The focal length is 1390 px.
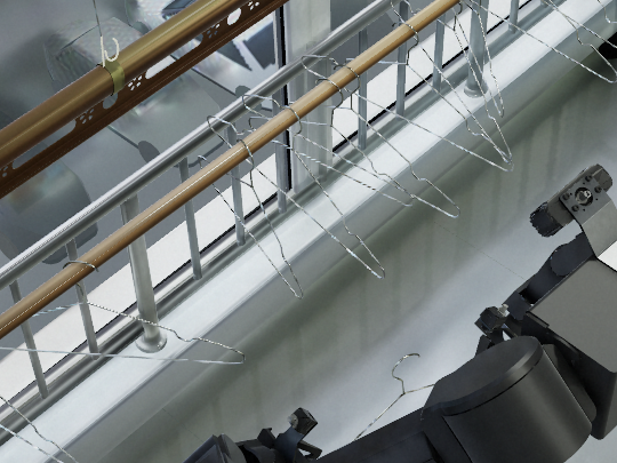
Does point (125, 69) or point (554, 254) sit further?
point (554, 254)

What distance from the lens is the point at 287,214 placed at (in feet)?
10.107

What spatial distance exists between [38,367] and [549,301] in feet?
4.877

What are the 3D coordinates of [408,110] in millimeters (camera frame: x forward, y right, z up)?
(3261, 234, 284)

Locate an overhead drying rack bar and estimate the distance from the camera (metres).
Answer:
(95,85), 1.585 metres

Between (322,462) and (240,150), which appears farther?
(240,150)

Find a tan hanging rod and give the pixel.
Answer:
(138, 224)

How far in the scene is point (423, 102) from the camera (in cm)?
329.2

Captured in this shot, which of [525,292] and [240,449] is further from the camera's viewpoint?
[525,292]

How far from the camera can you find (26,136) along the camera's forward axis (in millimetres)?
1539

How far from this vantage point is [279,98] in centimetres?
280.0

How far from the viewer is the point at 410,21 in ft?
6.859

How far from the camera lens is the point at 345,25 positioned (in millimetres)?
2858

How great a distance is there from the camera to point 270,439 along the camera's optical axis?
1894mm

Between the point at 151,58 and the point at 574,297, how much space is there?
57.5 cm

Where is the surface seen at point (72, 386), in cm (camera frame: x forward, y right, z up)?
(279.1, -47.5, -31.3)

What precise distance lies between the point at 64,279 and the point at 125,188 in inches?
32.61

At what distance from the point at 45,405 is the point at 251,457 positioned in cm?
101.2

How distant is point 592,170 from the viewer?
1.455 m
